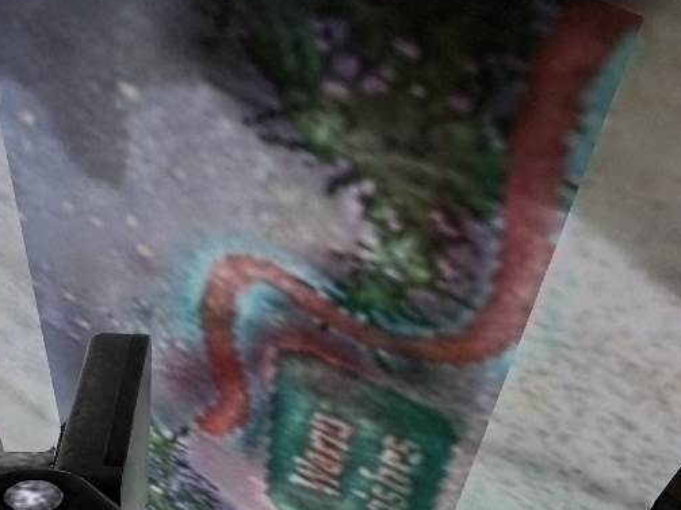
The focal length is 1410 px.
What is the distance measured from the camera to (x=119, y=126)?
18.4 centimetres

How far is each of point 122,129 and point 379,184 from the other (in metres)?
0.038

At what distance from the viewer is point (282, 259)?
0.191 metres

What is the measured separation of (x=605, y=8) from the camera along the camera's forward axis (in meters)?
0.131

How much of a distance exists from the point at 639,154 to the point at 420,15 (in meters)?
0.026

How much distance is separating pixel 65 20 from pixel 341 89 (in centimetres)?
3.7

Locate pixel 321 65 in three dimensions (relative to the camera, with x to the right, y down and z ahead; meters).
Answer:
(-0.002, -0.021, 0.155)

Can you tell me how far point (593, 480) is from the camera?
20.0 centimetres

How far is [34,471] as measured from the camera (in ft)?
0.396

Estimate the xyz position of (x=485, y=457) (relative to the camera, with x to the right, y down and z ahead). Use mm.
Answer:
(22, 30, 210)

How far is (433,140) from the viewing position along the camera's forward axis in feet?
0.513

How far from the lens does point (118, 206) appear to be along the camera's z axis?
0.200 m

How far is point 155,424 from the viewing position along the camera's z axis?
0.258 m

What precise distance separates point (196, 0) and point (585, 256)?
52 mm

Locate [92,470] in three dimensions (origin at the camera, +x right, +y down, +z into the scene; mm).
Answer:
(-23, 20, 127)

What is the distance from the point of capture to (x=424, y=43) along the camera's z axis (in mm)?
145
